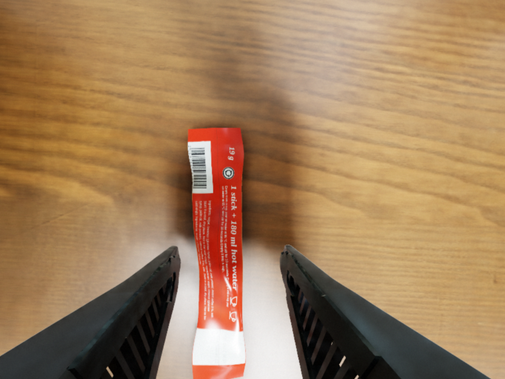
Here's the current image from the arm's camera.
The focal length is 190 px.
[request] How far left/right must the TCP travel to sit in line with the spot at pixel column 183, row 93? [mm]
[reply] About 30 millimeters left, I think.
[request] Which horizontal and vertical shift centers the end effector on the spot at pixel column 75, row 140? [mm]
[reply] Correction is 96 millimeters left and 51 millimeters up.
[request] For alignment with the spot at pixel column 6, row 9, how should the TCP move sideways and vertically in the tool frame? [mm]
[reply] You'd go 133 millimeters left and 121 millimeters up.
[request] How far forward, along the gripper's axis, is the spot at pixel column 183, row 93 from the tips of the jaws? [mm]
[reply] 62 millimeters more.
[request] How far away from the viewer does the spot at pixel column 75, row 140 sit? [mm]
[reply] The depth is 115 millimeters.
[request] The spot at pixel column 6, row 9 is how far from the camera? [mm]
[reply] It's 111 millimeters away.
